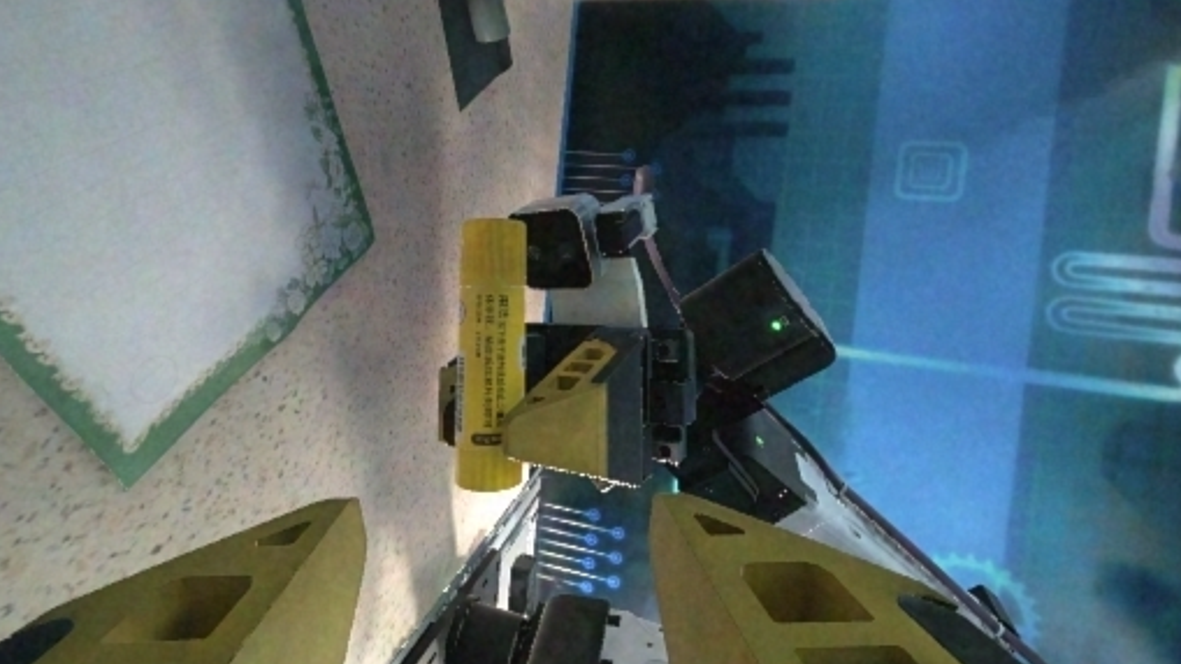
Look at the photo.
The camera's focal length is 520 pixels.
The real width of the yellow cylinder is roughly 2.4cm.
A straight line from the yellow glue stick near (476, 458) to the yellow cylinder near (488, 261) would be 6.9cm long.
